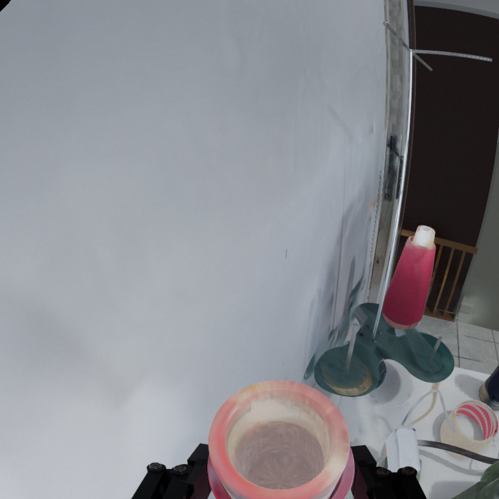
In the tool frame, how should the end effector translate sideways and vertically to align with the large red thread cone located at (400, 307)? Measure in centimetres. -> Move 18.6 cm to the right and 7.3 cm up.
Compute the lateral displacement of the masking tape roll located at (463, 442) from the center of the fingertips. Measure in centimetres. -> Something like 26.6 cm to the right.
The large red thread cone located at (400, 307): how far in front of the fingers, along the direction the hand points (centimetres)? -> That'd be 30.5 cm.
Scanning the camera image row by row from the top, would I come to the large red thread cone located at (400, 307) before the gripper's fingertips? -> Yes.
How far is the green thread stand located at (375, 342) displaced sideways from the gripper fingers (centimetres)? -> About 14.3 cm to the right.
